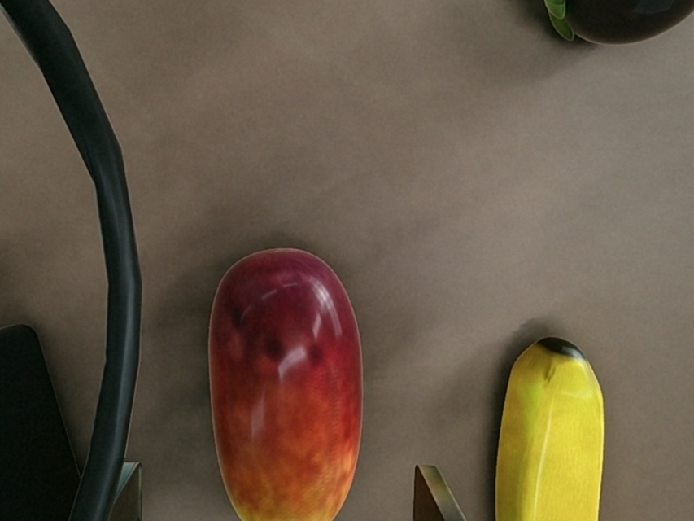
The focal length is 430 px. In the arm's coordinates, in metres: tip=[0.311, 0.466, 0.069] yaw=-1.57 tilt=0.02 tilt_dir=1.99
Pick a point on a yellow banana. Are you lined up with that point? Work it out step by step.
Yellow banana: at (552, 431)
Spot straight below the gripper: (278, 451)
Gap right in the image ≈ 0.111 m
Gap up in the image ≈ -0.002 m
Image right, in the arm's axes = (cos(yaw), sin(yaw)) = (cos(-1.57), sin(-1.57)) = (0.001, -1.000)
Image up, in the arm's axes = (-sin(yaw), cos(yaw)) = (1.000, 0.001)
Move = gap right · image right + gap up · image up = 0.111 · (0.001, -1.000) + (-0.002) · (1.000, 0.001) = (-0.002, -0.111) m
New position = tip + move = (0.311, 0.466) + (-0.002, -0.111) = (0.309, 0.355) m
Distance to move = √((-0.002)² + (-0.111)²) = 0.111 m
Lined up (within 0.02 m)? 0.111 ≥ 0.02, so no
